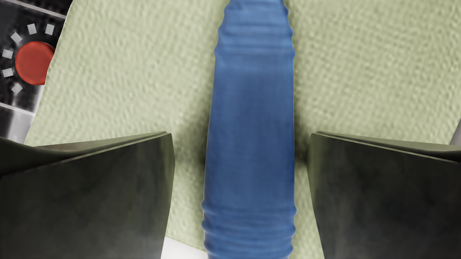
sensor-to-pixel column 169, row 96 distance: 0.121 m
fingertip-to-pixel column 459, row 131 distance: 0.060 m
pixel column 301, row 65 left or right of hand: right
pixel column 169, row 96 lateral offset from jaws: left by 0.019 m
